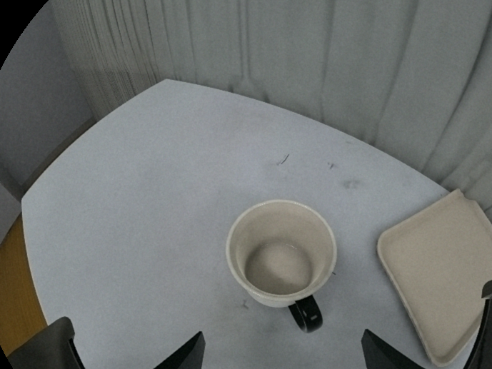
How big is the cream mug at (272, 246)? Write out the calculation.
Actual size ≈ 7.9 cm
Endpoints: (235, 220), (325, 282)
Size in the image = sqrt((325 - 235)^2 + (282 - 220)^2) = 109 px
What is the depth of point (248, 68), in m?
0.36
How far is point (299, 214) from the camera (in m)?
0.17
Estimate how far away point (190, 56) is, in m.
0.40
